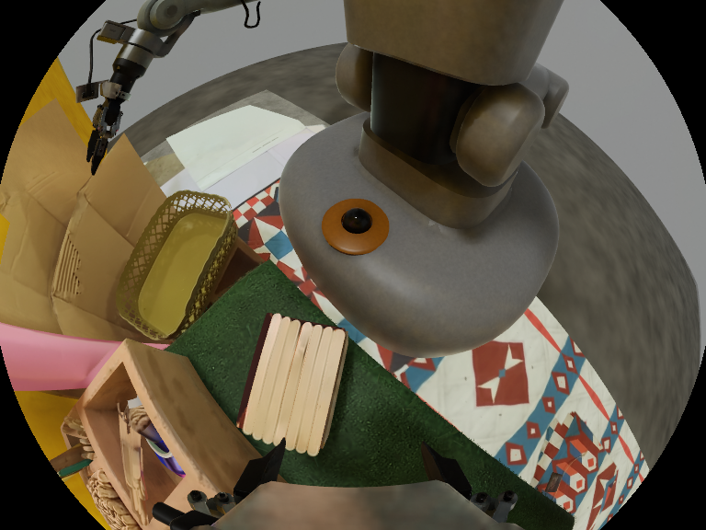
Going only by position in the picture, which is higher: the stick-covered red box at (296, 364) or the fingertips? the stick-covered red box at (296, 364)
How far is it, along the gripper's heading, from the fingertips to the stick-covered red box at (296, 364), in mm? 42 millimetres
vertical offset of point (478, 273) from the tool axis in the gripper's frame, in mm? up 121 millimetres
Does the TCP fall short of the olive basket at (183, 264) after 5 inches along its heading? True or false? true
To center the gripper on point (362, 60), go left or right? right
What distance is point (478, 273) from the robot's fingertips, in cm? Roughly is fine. 26 centimetres
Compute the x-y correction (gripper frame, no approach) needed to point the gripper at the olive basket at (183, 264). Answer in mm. left 319 millimetres; up 140 millimetres
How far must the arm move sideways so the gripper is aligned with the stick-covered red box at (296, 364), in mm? left 46 millimetres
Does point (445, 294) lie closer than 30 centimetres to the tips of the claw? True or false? true
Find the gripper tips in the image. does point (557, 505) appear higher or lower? lower
